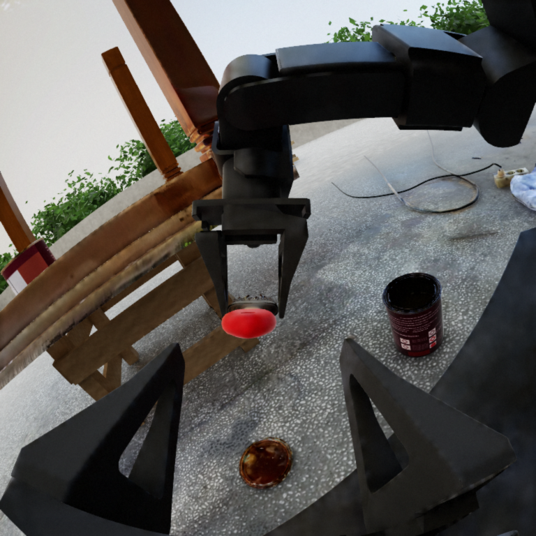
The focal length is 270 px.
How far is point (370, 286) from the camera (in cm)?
68.7
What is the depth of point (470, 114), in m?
0.170
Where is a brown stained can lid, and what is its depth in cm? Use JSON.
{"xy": [273, 456], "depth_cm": 40.2}
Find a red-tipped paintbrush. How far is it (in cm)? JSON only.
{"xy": [260, 323], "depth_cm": 11.7}
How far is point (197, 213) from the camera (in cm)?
22.0
